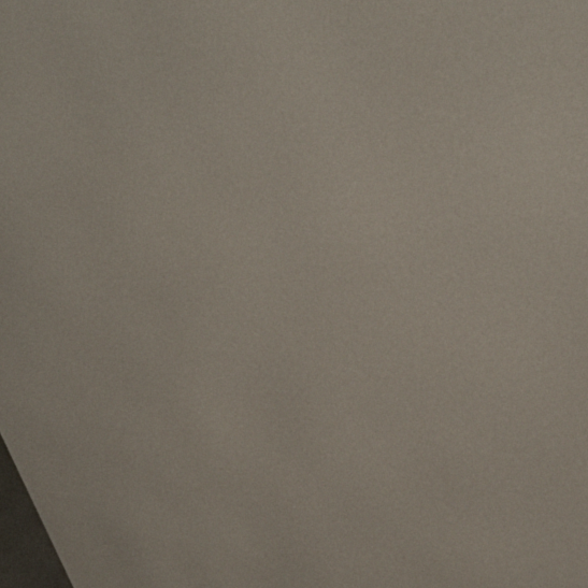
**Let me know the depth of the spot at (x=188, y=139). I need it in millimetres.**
727 mm

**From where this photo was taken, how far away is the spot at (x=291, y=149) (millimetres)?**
665 mm

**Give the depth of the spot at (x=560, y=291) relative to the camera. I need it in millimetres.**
584 mm

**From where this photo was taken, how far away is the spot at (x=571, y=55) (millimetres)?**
501 mm

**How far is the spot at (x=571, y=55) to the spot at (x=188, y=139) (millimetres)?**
331 mm

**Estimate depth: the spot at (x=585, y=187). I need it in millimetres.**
536 mm

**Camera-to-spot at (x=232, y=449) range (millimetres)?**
926 mm

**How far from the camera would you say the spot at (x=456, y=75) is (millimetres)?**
552 mm

